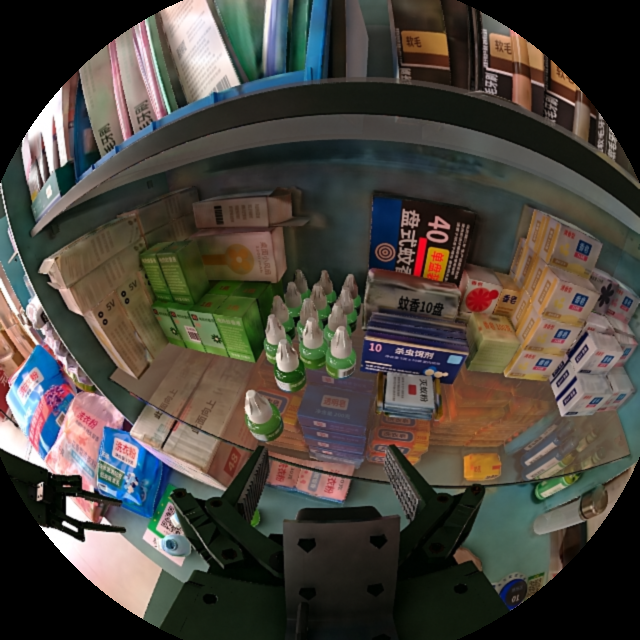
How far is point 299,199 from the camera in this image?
35.2 centimetres

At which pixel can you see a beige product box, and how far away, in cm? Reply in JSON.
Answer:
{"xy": [150, 333], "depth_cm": 33.4}

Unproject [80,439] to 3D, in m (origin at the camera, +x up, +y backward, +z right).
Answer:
(-0.316, -0.347, -0.634)

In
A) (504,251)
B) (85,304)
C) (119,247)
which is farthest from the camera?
(504,251)

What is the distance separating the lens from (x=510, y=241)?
29.0 centimetres

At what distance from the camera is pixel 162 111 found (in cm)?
8.0

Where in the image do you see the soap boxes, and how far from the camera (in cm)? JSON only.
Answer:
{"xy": [549, 360], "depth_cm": 24.2}

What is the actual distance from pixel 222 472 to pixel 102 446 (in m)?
0.368

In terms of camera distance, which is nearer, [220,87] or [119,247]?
[220,87]

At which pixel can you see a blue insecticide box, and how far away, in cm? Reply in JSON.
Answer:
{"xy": [380, 353], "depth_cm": 29.3}

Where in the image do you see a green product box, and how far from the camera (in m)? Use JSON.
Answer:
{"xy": [180, 254], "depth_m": 0.273}

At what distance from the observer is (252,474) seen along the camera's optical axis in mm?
118

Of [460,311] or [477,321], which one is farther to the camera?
[460,311]

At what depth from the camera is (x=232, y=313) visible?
0.297 meters

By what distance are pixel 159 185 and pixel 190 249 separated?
234 millimetres

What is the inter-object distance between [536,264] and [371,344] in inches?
10.62

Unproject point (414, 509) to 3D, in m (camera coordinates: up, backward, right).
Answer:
(-0.099, -0.091, 0.049)

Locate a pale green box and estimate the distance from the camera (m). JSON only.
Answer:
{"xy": [484, 336], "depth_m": 0.272}

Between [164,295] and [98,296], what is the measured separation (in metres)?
0.111

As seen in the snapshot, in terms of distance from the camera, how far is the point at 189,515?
0.068 metres

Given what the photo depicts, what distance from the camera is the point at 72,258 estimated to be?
0.174m

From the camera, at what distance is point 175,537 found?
0.275m
